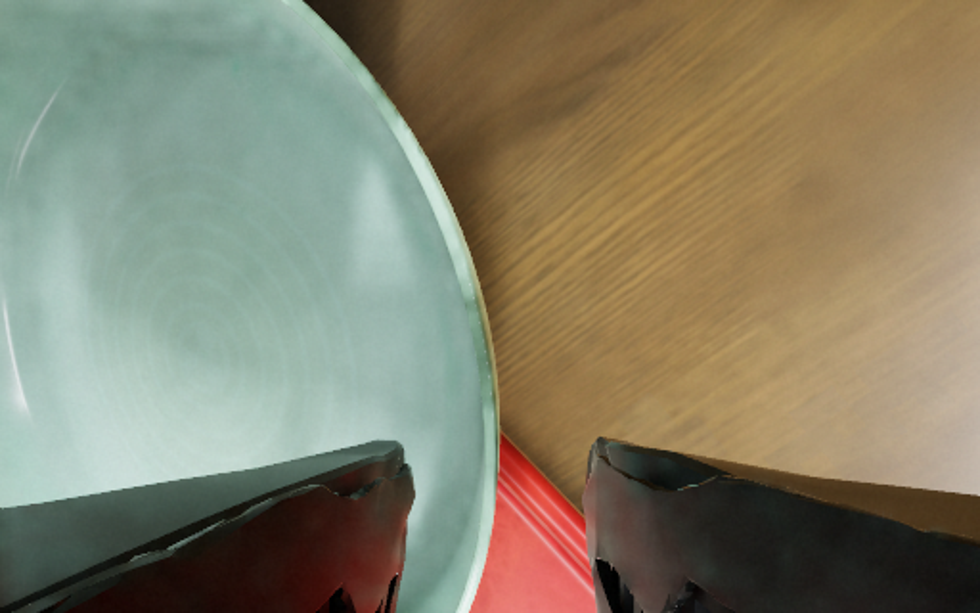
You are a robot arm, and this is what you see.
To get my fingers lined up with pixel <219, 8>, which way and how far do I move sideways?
left: 5.9cm
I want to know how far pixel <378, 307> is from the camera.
approx. 11.1cm
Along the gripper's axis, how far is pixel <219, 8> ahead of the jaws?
approx. 4.9cm
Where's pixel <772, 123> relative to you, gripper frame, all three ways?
right: 5.7cm, up: 5.8cm, forward: 4.2cm
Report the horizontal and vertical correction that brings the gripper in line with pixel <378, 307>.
left: 2.5cm, up: 2.0cm
